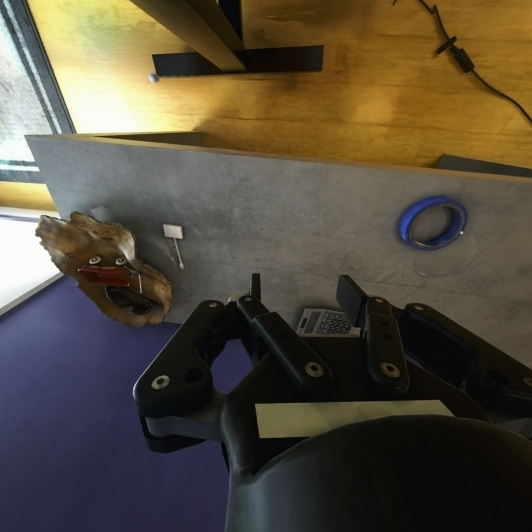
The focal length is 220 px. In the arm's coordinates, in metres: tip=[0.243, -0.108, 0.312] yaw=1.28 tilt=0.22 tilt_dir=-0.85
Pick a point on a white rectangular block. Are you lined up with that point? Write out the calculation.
White rectangular block: pixel (174, 232)
Where the gripper would land: (295, 195)
Gap right in the image ≈ -0.241 m
Gap up in the image ≈ -0.090 m
Image right, in the arm's axes = (cos(yaw), sin(yaw)) = (cos(1.28), sin(1.28)) = (0.287, 0.958)
Image up, in the arm's axes = (-sin(yaw), cos(yaw)) = (-0.958, 0.287)
Move = gap right × image right + gap up × image up = -0.241 × (0.287, 0.958) + (-0.090) × (-0.958, 0.287) = (0.017, -0.257) m
Target = tip + move = (0.243, -0.108) + (0.017, -0.257) = (0.260, -0.365) m
Distance to move = √(0.017² + (-0.257)²) = 0.258 m
Lined up (within 0.02 m)? 0.258 ≥ 0.02, so no
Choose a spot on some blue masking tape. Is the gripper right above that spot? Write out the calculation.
Blue masking tape: pixel (460, 222)
Where the gripper would land: (295, 195)
Gap right in the image ≈ 0.281 m
Gap up in the image ≈ -0.022 m
Image right, in the arm's axes = (cos(yaw), sin(yaw)) = (cos(1.28), sin(1.28)) = (0.287, 0.958)
Image up, in the arm's axes = (-sin(yaw), cos(yaw)) = (-0.958, 0.287)
Move = gap right × image right + gap up × image up = 0.281 × (0.287, 0.958) + (-0.022) × (-0.958, 0.287) = (0.102, 0.263) m
Target = tip + move = (0.243, -0.108) + (0.102, 0.263) = (0.345, 0.155) m
Distance to move = √(0.102² + 0.263²) = 0.282 m
Lined up (within 0.02 m)? 0.282 ≥ 0.02, so no
